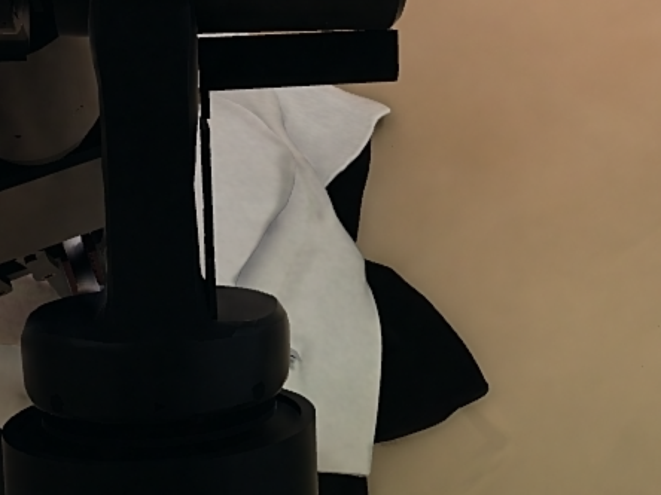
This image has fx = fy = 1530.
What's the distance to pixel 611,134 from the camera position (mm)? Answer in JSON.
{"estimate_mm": 896}
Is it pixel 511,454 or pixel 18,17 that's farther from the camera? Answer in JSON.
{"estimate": "pixel 511,454"}
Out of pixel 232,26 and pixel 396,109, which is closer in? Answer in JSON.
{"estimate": "pixel 232,26"}
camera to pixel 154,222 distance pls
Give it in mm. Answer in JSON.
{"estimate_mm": 335}
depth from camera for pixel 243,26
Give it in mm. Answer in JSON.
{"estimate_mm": 336}
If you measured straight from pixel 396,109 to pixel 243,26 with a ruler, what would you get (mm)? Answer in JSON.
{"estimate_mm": 573}
